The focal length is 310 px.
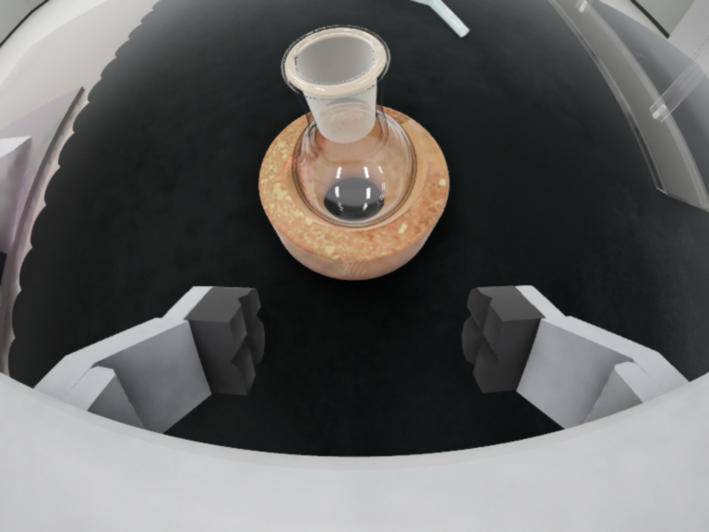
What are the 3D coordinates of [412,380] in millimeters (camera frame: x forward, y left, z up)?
(127, -25, -49)

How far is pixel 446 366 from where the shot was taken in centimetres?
12.8

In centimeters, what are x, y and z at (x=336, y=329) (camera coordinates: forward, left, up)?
(13.3, 0.8, -2.7)

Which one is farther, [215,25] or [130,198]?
[215,25]

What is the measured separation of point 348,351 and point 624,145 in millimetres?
263

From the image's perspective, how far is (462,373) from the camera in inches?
5.01

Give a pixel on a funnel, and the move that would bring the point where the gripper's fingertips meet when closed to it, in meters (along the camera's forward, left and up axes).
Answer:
[450,17], offset (0.118, -0.075, 0.212)

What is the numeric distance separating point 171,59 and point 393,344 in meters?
0.280

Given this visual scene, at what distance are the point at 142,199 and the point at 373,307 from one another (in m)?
0.145

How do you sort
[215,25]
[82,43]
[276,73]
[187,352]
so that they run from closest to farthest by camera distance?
[187,352] < [276,73] < [215,25] < [82,43]

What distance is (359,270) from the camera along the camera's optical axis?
12.2cm

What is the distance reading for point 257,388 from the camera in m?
0.125

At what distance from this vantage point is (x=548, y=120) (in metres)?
0.174

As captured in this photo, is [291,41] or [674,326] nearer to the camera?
[674,326]

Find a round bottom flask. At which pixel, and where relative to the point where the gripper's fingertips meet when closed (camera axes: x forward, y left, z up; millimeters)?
[354, 177], offset (27, 2, 39)

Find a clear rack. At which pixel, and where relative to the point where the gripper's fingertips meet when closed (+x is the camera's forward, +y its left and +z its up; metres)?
(631, 78), offset (0.123, -0.290, 0.208)

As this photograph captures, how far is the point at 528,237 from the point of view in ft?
0.482

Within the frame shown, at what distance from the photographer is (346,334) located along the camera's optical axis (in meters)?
0.132

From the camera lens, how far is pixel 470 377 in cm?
12.7

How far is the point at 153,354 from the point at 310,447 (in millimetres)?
98
